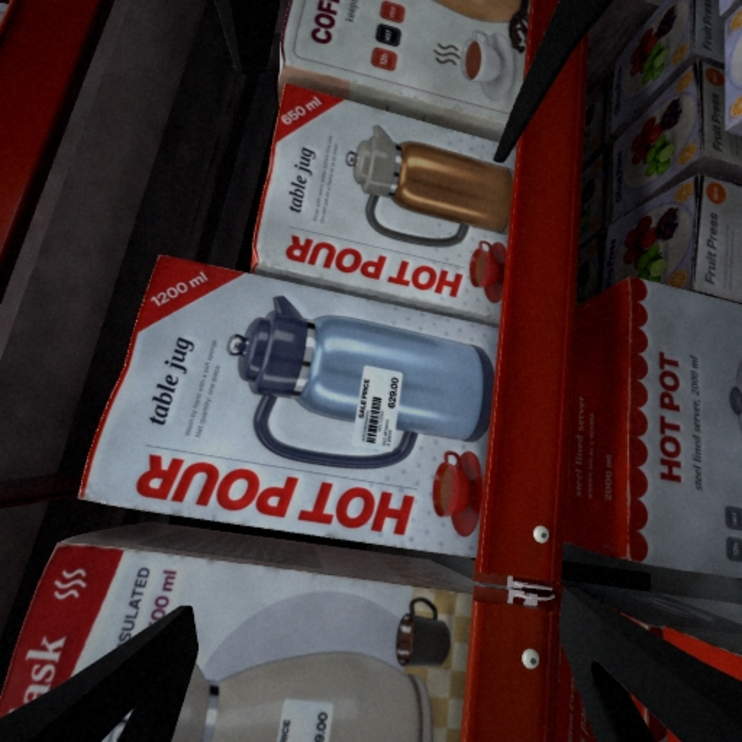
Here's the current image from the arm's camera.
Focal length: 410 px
<question>Quick one: fingertip distance to the surface at column 638, row 280? A rough figure will do.</question>
<answer>34 centimeters</answer>
<question>Quick one: fingertip distance to the surface at column 264, row 12? A rough figure will do.</question>
<answer>18 centimeters</answer>
<question>Quick one: fingertip distance to the surface at column 680, row 451? A rough figure will do.</question>
<answer>30 centimeters</answer>
